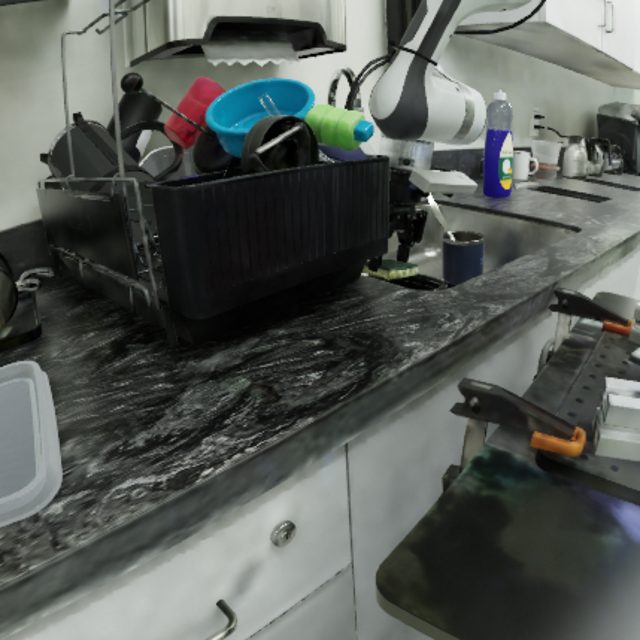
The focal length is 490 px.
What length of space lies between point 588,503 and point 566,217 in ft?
2.74

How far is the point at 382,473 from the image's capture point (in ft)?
1.46

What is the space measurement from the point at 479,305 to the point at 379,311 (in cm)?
11.3

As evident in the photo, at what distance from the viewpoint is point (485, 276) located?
61.0cm

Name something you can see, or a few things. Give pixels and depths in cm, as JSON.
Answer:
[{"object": "black dish rack", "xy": [312, 248], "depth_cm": 46.6}, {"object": "clear plastic container lid", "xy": [0, 422], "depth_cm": 35.8}]

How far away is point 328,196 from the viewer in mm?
462

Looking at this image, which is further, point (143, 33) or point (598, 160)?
point (598, 160)

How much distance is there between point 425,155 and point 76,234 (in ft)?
1.70

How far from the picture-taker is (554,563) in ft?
0.81

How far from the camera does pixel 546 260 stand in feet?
2.20

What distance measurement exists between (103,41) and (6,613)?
80.4 cm

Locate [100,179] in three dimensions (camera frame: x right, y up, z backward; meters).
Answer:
(-0.215, 0.139, -0.438)

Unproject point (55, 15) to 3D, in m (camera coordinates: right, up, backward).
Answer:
(-0.427, 0.490, -0.608)

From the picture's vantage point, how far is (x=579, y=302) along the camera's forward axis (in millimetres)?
520

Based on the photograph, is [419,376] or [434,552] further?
[419,376]

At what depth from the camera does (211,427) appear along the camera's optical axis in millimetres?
346

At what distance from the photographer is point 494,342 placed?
1.667 feet

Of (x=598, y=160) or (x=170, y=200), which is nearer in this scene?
(x=170, y=200)
